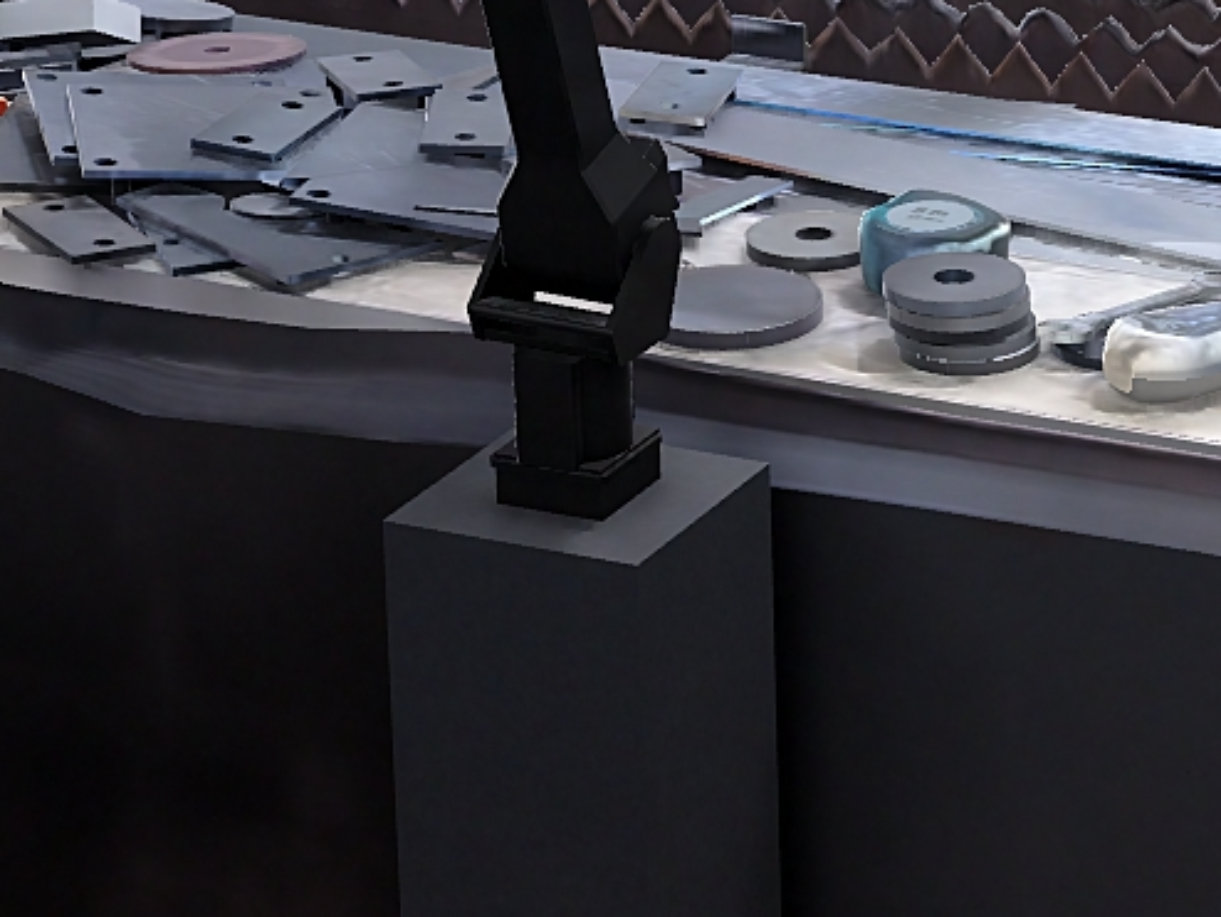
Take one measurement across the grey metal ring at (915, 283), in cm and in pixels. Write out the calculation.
Physical size ≈ 7.3 cm
Edge pixels: (883, 284), (1025, 284)
Size in the image = 1025 - 883 = 142 px
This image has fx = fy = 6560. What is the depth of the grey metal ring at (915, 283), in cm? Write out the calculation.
Depth = focal length · physical size / size in the image = 6560 · 7.3 / 142 = 337.2 cm
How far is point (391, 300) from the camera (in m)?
3.473
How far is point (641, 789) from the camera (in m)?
3.171
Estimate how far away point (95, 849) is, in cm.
357.7
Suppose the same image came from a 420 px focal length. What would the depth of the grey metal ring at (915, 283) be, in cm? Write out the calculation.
Depth = focal length · physical size / size in the image = 420 · 7.3 / 142 = 21.6 cm
